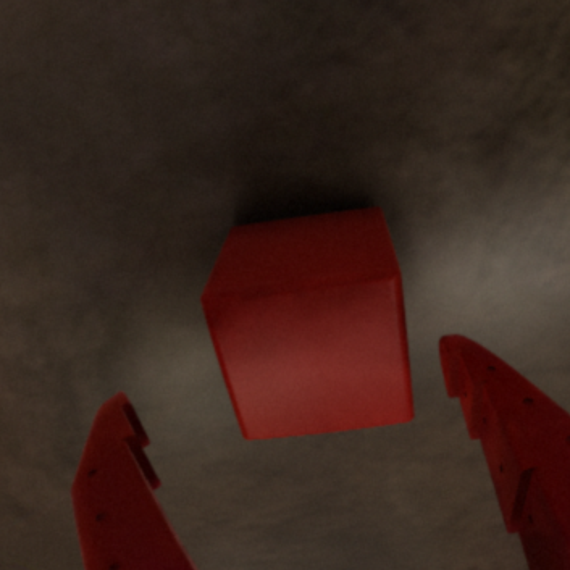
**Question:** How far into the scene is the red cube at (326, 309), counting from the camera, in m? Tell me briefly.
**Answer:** Approximately 0.096 metres.

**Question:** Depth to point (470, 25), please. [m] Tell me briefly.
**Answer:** Looks like 0.105 metres.

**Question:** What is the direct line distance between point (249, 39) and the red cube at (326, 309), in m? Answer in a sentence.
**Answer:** The distance is about 0.064 metres.

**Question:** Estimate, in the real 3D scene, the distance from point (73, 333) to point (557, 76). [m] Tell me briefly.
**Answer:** Best guess: 0.150 metres.

